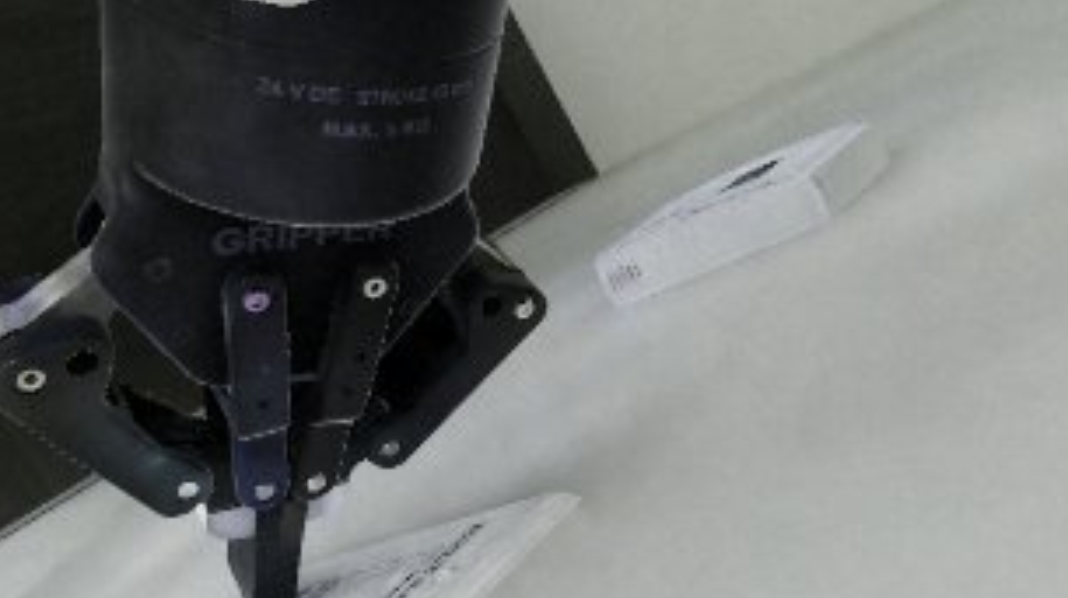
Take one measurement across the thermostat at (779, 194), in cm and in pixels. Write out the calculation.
True size ≈ 13.5 cm
Endpoints: (599, 270), (885, 151)
Apparent size = √((885 - 599)² + (270 - 151)²) = 310 px
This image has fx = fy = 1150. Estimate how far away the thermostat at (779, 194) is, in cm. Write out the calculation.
Depth = focal length · true size / apparent size = 1150 · 13.5 / 310 = 50.1 cm
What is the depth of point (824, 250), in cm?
39.9
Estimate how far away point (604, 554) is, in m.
0.228
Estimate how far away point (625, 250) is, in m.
0.505
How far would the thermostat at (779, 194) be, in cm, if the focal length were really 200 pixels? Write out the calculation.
Depth = focal length · true size / apparent size = 200 · 13.5 / 310 = 8.7 cm
